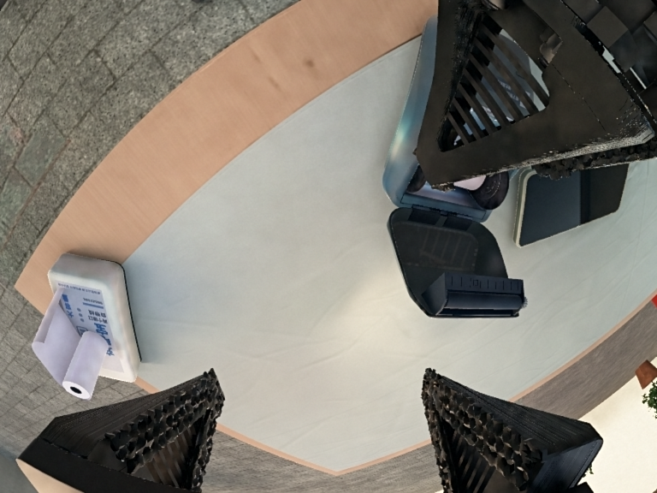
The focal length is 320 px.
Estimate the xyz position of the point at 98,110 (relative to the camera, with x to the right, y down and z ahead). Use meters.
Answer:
(-0.535, -0.316, 0.570)

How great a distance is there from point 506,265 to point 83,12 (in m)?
0.914

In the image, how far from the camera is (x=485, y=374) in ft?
1.398

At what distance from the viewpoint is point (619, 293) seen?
1.299 ft

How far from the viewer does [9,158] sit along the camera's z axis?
1.824 ft

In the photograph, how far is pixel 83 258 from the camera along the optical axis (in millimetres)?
213

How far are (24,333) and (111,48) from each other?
1.227 meters

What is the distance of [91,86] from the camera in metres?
0.532

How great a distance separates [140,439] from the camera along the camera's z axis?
0.202ft

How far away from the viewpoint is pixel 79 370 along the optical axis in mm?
195

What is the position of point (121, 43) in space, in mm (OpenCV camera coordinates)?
(-449, -441, 499)

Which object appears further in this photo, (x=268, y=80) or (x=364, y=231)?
(x=364, y=231)

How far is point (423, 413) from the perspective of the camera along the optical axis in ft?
1.527

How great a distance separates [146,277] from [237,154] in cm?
13.3

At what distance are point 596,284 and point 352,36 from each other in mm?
466

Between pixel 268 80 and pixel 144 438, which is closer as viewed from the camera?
pixel 144 438

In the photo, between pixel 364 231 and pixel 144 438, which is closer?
pixel 144 438
